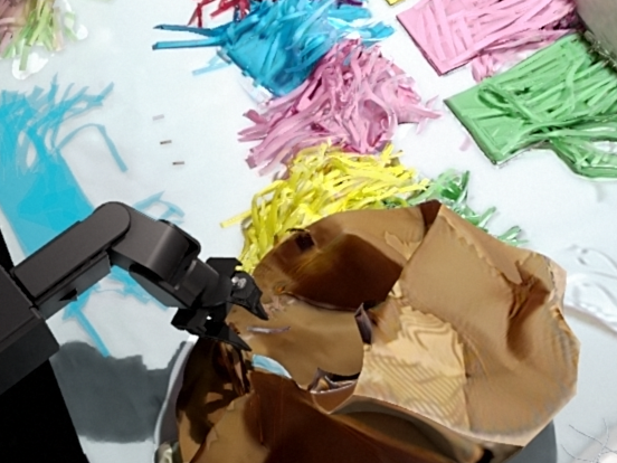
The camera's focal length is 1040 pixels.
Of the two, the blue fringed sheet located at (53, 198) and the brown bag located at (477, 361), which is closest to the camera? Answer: Between the blue fringed sheet located at (53, 198) and the brown bag located at (477, 361), the one more in the foreground is the brown bag.
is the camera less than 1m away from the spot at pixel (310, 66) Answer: no
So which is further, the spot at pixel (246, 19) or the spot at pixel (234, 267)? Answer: For the spot at pixel (246, 19) versus the spot at pixel (234, 267), the deeper object is the spot at pixel (246, 19).
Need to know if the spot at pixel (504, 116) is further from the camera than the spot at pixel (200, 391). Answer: yes
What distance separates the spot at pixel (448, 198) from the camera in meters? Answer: The image puts the spot at pixel (448, 198) at a depth of 1.48m.
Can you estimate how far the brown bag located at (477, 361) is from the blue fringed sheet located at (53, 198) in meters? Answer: Taking depth into account, the blue fringed sheet located at (53, 198) and the brown bag located at (477, 361) are 0.63m apart.
